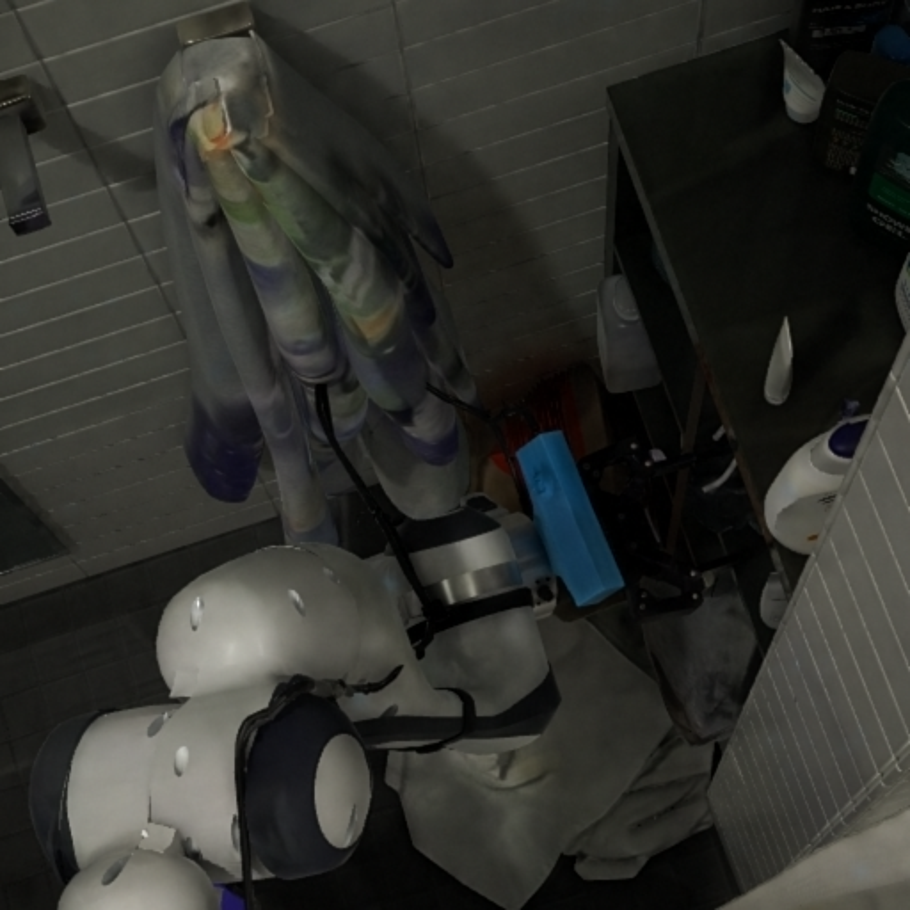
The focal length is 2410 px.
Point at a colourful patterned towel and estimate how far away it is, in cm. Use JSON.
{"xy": [297, 198], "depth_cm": 157.8}
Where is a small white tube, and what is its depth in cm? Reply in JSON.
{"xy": [807, 98], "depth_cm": 179.7}
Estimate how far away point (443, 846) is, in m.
2.622
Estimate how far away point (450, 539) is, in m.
1.777
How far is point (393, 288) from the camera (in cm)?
176.1
